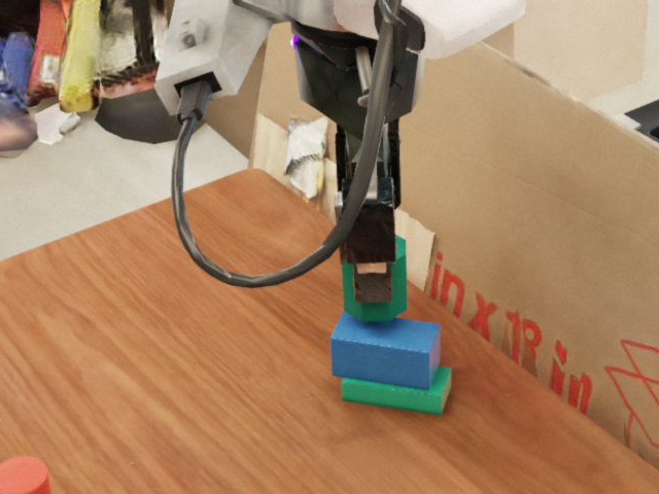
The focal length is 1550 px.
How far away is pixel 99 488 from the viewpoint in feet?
2.864

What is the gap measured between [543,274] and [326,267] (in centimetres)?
16.6

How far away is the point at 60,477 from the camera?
882 millimetres

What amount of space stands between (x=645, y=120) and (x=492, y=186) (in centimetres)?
45.5

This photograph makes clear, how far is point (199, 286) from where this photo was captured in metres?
1.033

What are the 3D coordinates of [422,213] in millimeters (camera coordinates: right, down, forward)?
(62, -22, 1036)

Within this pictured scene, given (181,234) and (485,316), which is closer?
(181,234)

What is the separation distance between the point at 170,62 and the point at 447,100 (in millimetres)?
279

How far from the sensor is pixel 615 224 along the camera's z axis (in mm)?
887

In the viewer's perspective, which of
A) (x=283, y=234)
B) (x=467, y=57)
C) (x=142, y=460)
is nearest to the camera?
(x=142, y=460)

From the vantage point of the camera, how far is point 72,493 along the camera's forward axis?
870mm

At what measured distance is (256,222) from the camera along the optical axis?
1.096m

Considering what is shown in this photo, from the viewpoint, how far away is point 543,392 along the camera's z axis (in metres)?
0.927

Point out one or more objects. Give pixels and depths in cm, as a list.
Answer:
- blue block [411,345]: 89.8 cm
- crumpled silver wrapper [309,153]: 112.4 cm
- flat green block [427,403]: 91.0 cm

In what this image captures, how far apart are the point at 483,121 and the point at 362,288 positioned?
154 mm

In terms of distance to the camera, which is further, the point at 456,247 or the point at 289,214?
the point at 289,214

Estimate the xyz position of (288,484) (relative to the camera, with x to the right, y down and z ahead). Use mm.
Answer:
(-23, 133, 869)

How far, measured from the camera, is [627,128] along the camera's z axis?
2.845 ft
